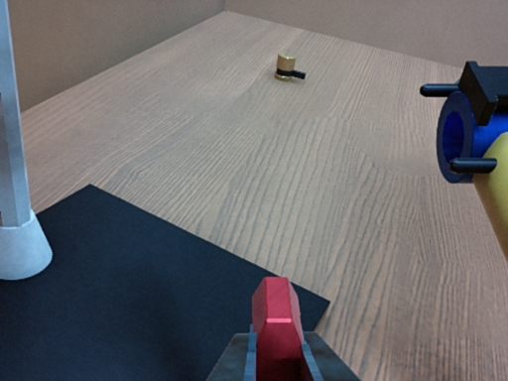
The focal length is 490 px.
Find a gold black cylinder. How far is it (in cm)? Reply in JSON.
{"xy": [288, 71], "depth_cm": 74.5}
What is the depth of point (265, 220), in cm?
44.7
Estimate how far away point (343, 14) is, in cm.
98.7
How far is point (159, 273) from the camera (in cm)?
35.0
